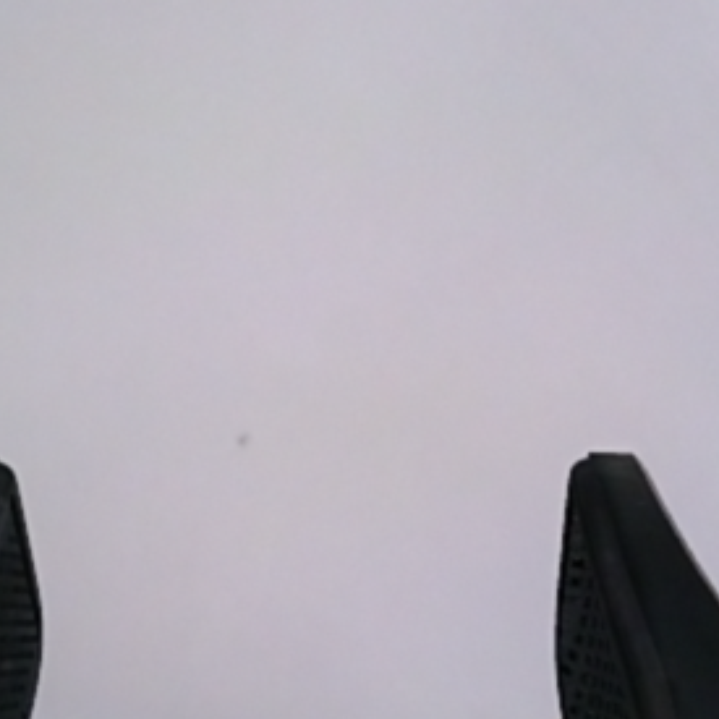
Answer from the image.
20 inches — is point x=396, y=45 closer than that to the camera?
=> Yes.
20 inches — is point x=573, y=299 closer than that to the camera?
=> Yes.
5 inches — is point x=304, y=30 closer than that to the camera?
=> No.
16 inches — is point x=50, y=652 closer than that to the camera?
=> Yes.
10 inches — is point x=613, y=600 closer than that to the camera?
=> Yes.
15 inches — is point x=278, y=254 closer than that to the camera?
=> Yes.
How far is point x=278, y=254 from point x=613, y=600?
=> 6.1 inches.
Find the distance between point x=281, y=508 and the camera.
=> 11.1 inches.
